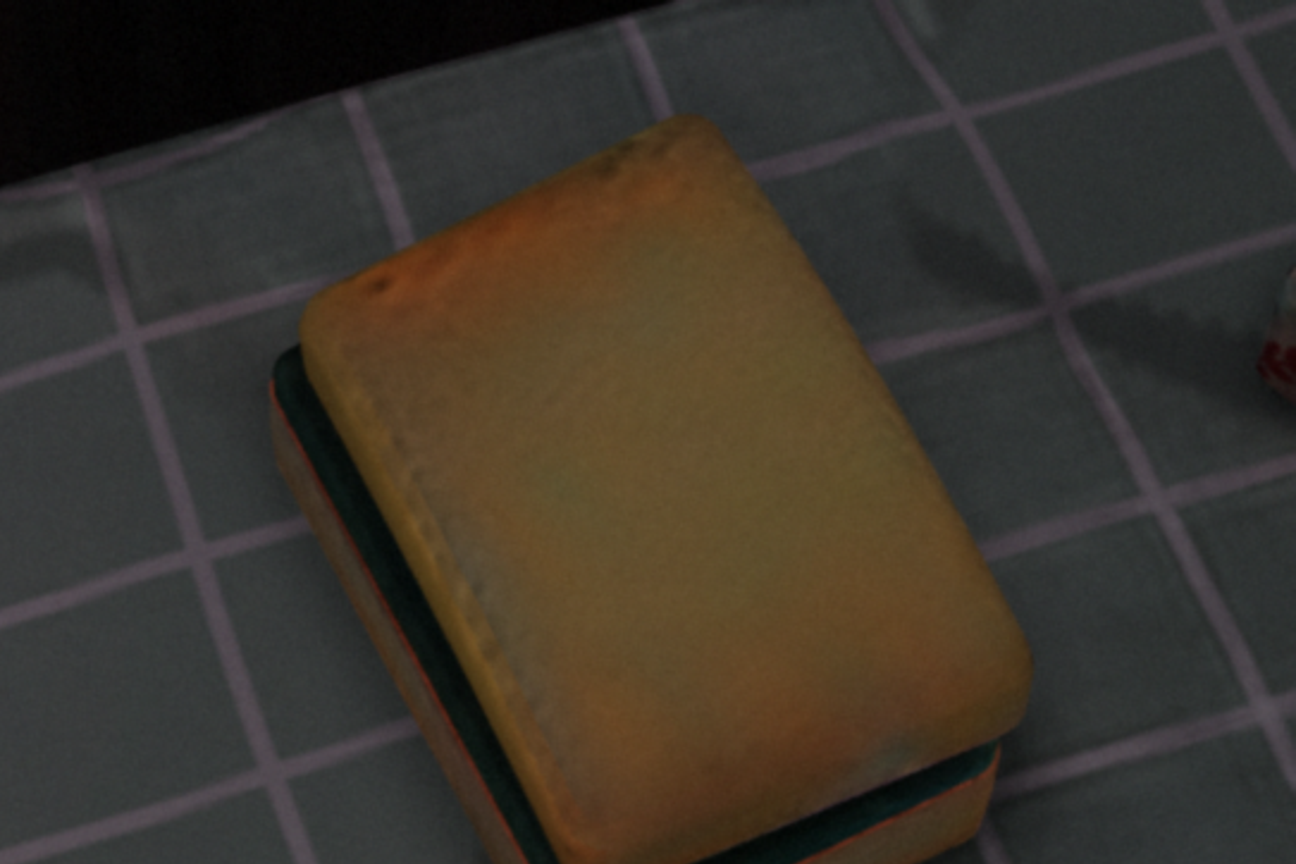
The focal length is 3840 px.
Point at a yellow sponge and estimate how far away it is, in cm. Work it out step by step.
Location: (745, 578)
Edges: (506, 198), (823, 808)
Apparent size = √((823 - 506)² + (808 - 198)²) = 687 px
Physical size ≈ 9.9 cm
Distance from the camera = focal length × physical size / apparent size = 3840 × 9.9 / 687 = 55.3 cm
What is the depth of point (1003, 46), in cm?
62.4
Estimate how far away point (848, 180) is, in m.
0.611
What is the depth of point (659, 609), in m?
0.509
